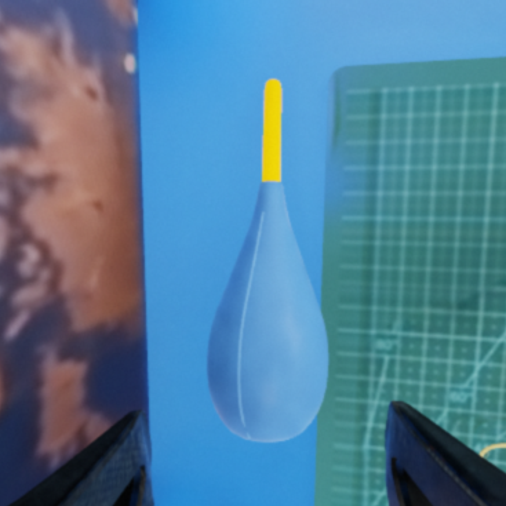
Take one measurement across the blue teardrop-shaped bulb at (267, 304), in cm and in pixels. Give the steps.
Physical size ≈ 13.7 cm
Opposite edges: (267, 79), (267, 442)
Apparent size = 442 − 79 = 363 px
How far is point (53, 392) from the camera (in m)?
0.12
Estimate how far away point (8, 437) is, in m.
0.10
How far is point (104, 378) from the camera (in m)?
0.15
